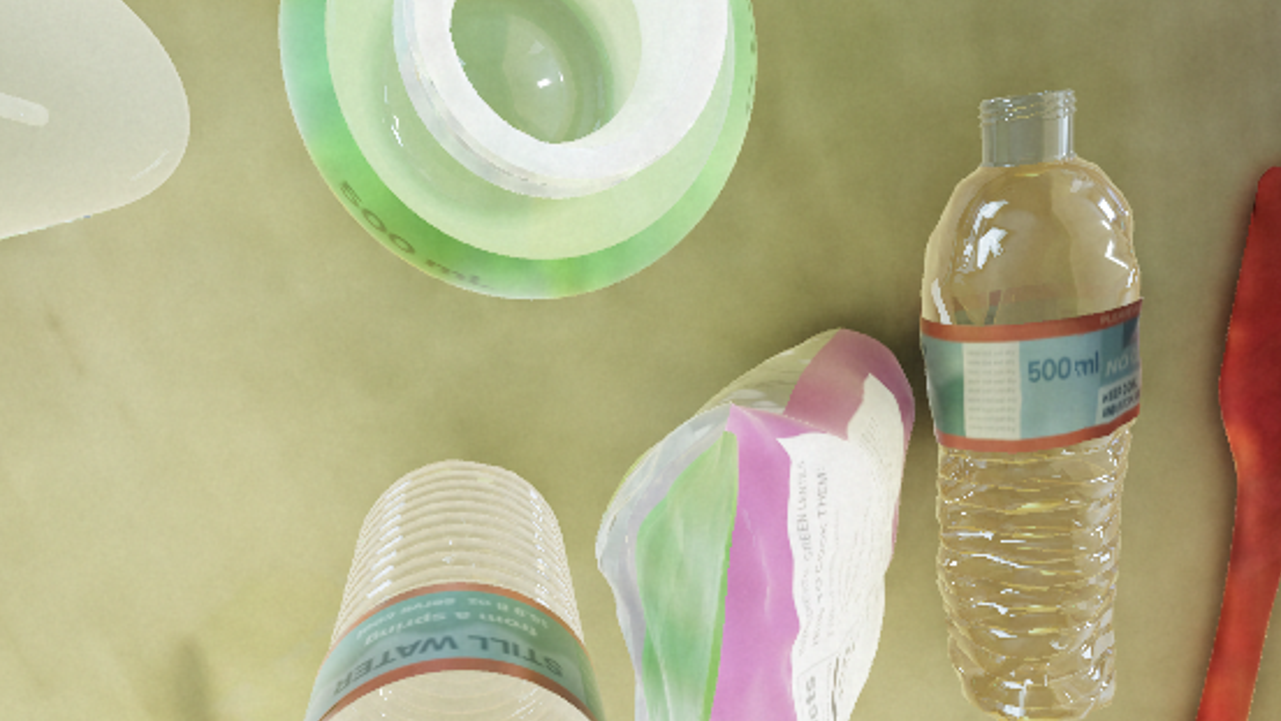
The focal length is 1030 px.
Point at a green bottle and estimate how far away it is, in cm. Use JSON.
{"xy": [457, 86], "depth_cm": 8.5}
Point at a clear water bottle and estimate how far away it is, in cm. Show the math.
Pixel: (1004, 272)
Opposite edges: (931, 406), (1139, 406)
Apparent size = 1139 - 931 = 208 px
Physical size: about 6.0 cm
Depth = focal length * physical size / apparent size = 1030 * 6.0 / 208 = 29.7 cm
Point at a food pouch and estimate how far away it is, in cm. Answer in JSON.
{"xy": [712, 508], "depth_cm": 12.4}
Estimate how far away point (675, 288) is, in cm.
30.3
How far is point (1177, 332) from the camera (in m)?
0.341
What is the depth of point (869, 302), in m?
0.316
